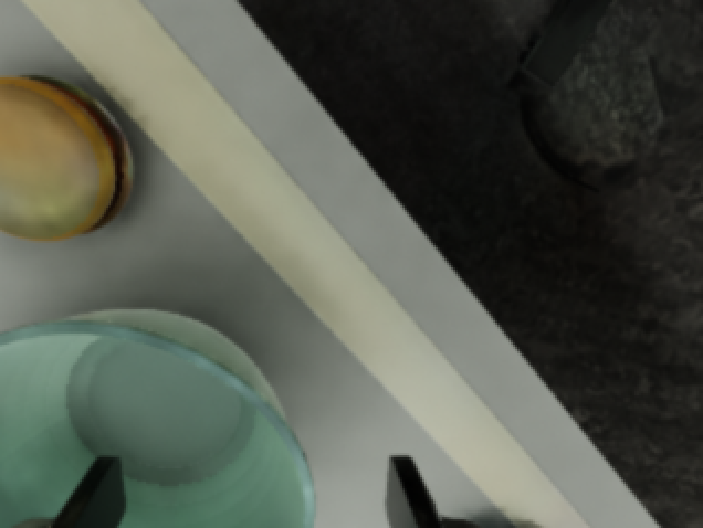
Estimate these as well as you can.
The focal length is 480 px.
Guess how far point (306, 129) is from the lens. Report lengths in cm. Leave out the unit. 22.2
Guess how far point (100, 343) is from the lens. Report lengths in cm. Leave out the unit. 23.2
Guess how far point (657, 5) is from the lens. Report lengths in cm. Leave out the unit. 101.3
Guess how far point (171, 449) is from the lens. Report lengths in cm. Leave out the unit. 25.6
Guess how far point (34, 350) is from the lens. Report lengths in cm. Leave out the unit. 19.8
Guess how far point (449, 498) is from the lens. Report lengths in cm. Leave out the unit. 29.4
